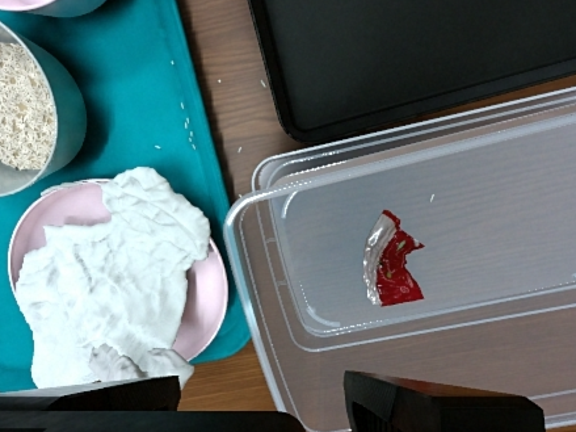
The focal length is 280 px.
Question: what's the forward distance to pixel x=29, y=363 from the fingertips along the approach axis
Report lengths in mm.
Answer: 178 mm

Question: How far laterally do the gripper fingers have to travel to be aligned with the white crumpled napkin located at x=110, y=302? Report lengths in mm.
Answer: left by 132 mm

Question: What is the forward (approach-axis) distance from the jaw tips to the white crumpled napkin located at x=110, y=302? Report lengths in mm.
Answer: 104 mm

Question: how much up/down does the arm need to go, in the end effector's frame, to face the white crumpled napkin located at x=110, y=302 straight on
Report lengths in mm.
Answer: up by 16 mm

Question: How far the fingers are from the rice located at x=19, y=116? Report lengths in mm.
Answer: 262 mm

Question: Measure how far pixel x=30, y=143 sits above or below the gripper's centerline in the wrist view. Report lengths in mm.
Answer: up by 141 mm

Question: What is the lateral distance, with direction, from the gripper tips to pixel x=30, y=143? Report lengths in mm.
Answer: left by 190 mm

